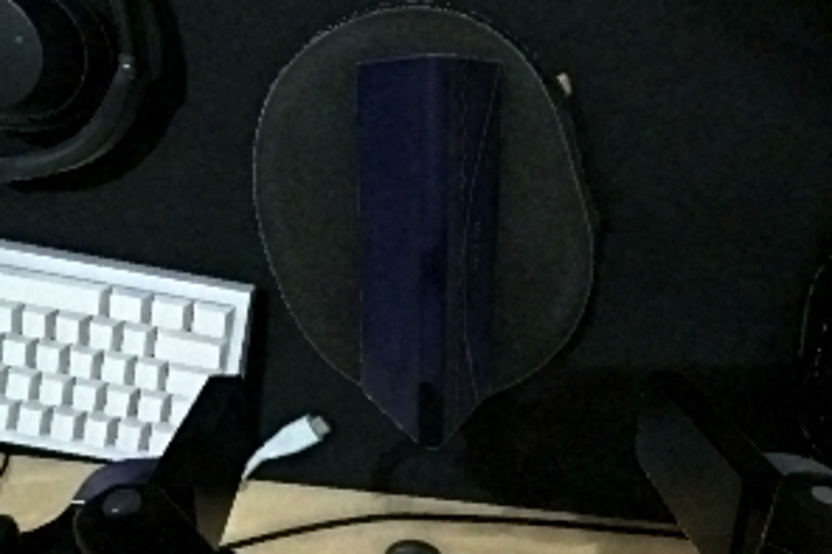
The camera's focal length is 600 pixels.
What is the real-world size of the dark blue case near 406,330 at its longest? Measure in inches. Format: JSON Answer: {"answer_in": 6.4}
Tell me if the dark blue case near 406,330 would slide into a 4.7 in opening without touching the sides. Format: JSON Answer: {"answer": true}
